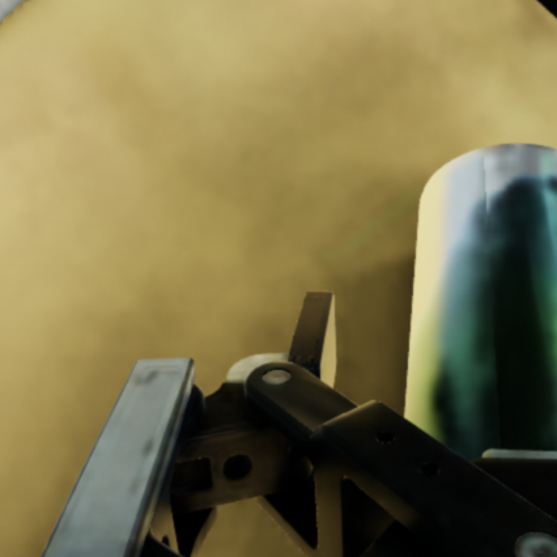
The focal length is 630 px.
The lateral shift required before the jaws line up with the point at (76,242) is 5 inches left.
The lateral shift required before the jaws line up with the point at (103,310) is 5 inches left.
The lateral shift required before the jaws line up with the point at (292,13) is 3 inches left.
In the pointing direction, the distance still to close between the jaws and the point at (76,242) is 2 inches.
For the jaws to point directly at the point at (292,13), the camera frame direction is up.
